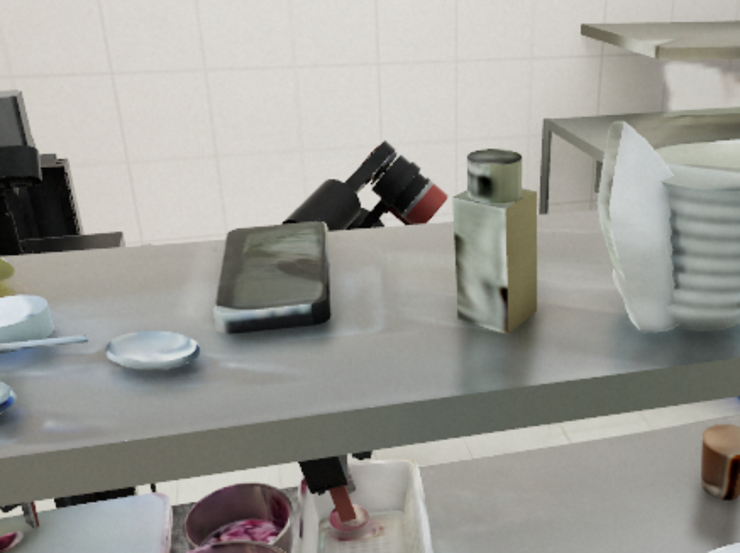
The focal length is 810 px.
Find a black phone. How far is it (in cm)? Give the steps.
Pixel: (266, 283)
Edges: (218, 282), (330, 272)
Size in the image = √((330 − 218)² + (282 − 272)²) = 112 px
Actual size ≈ 7.9 cm
Depth = focal length × actual size ÷ size in the image = 810 × 7.9 ÷ 112 = 57.1 cm
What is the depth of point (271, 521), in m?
1.01
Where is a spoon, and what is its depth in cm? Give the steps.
Pixel: (119, 349)
Edges: (105, 350), (199, 350)
Size in the image = 199 − 105 = 94 px
Actual size ≈ 5.8 cm
Depth = focal length × actual size ÷ size in the image = 810 × 5.8 ÷ 94 = 50.0 cm
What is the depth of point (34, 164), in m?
1.05
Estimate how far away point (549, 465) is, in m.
1.18
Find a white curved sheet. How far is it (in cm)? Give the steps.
Pixel: (637, 185)
Edges: (633, 128), (640, 331)
Size in the image = √((640 − 633)² + (331 − 128)²) = 203 px
Actual size ≈ 13.0 cm
Depth = focal length × actual size ÷ size in the image = 810 × 13.0 ÷ 203 = 51.9 cm
